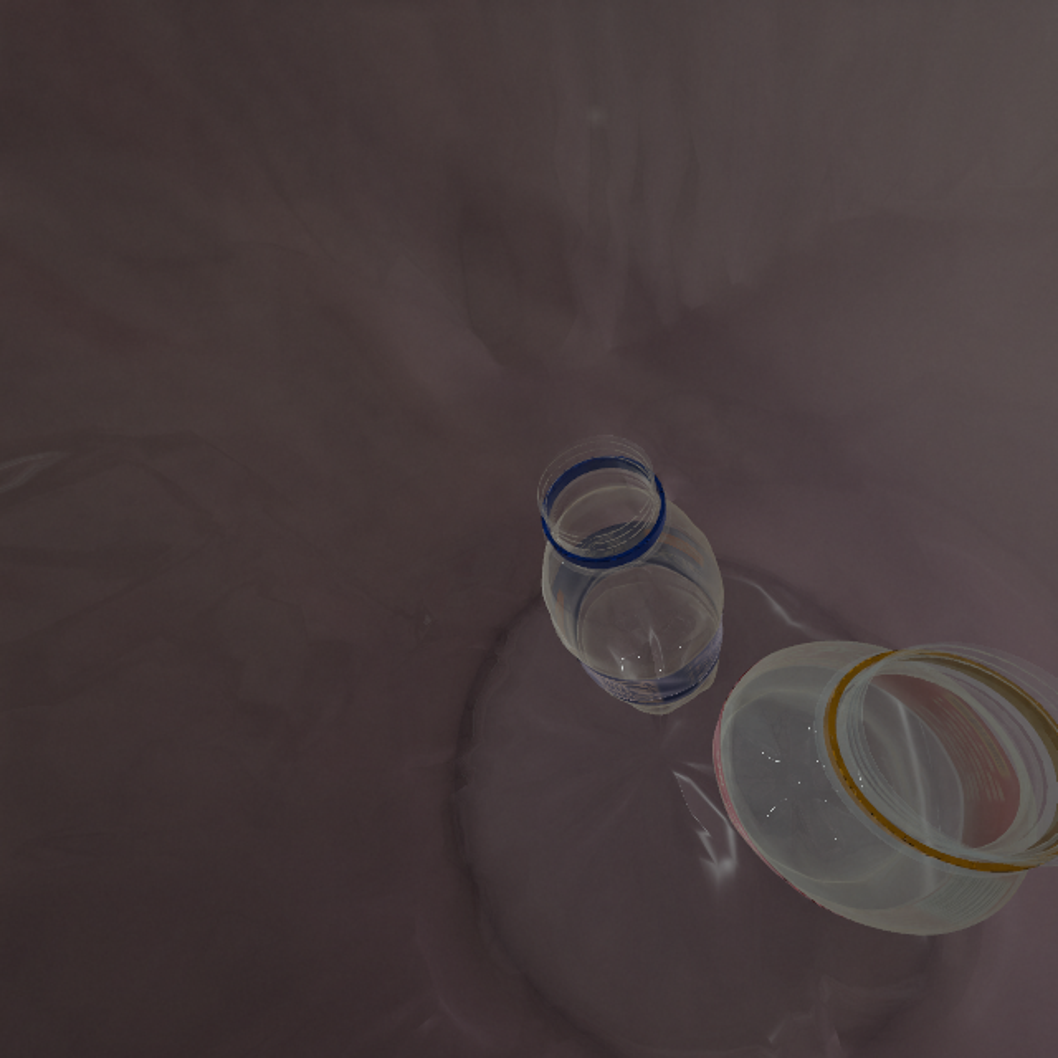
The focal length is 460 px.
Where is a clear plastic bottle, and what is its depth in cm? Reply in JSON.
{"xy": [655, 653], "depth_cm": 12.8}
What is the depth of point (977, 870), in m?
0.062
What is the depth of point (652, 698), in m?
0.167
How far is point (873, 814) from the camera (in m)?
0.068
